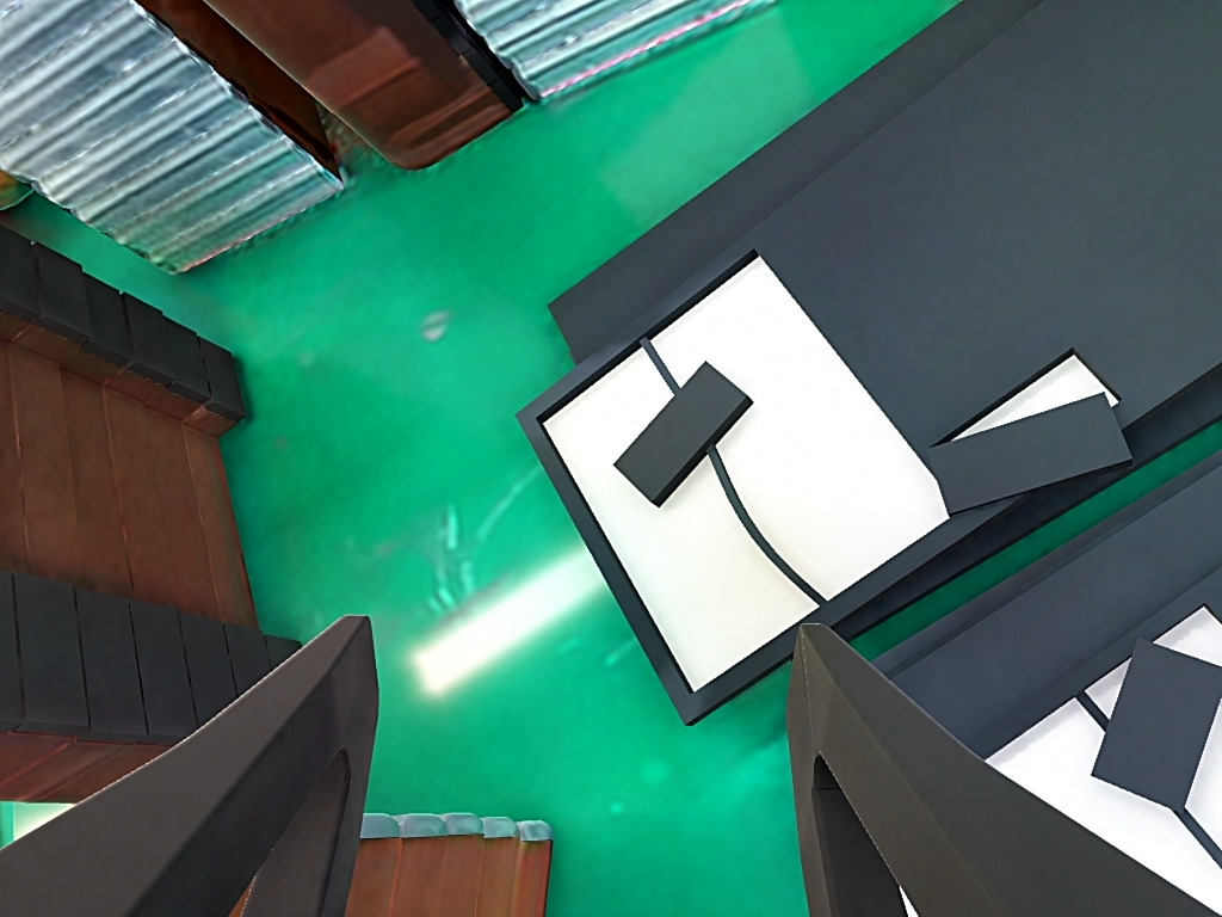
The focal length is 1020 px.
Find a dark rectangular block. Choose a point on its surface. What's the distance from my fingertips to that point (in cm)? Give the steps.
Where the fingertips would meet: pixel (584, 660), depth ≈ 11.9 cm
Dark rectangular block: pixel (717, 395), depth ≈ 24.6 cm
Ahead = object depth - fingertip depth = 24.6 - 11.9 = 12.7 cm
Right of the fingertips ≈ 2.9 cm
Down from the fingertips ≈ -3.9 cm
Total distance = sqrt(ahead^2 + right^2 + down^2) = sqrt(12.7^2 + 2.9^2 + (-3.9)^2) = 13.6 cm
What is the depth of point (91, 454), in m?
0.291
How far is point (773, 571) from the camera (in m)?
0.234
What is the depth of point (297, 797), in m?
0.090
